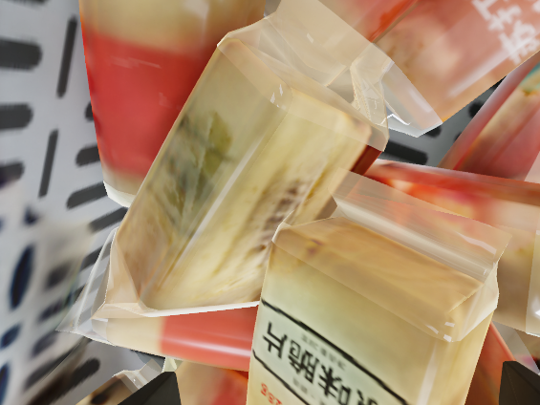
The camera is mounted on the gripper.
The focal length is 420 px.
Shift needed to aim at pixel [457, 48], excluding any forward motion? -> Right: 3.2cm, then up: 8.0cm.
How far do I need to slide sideways to line up with pixel [237, 243]? -> Left: 2.5cm.
Report pixel [237, 243]'s offset above or below the gripper's aim line in the end effector's frame. -> Up: 3.4cm.
How far must I push the gripper forward so the fingertips line up with pixel [237, 243]? -> 0.9cm.
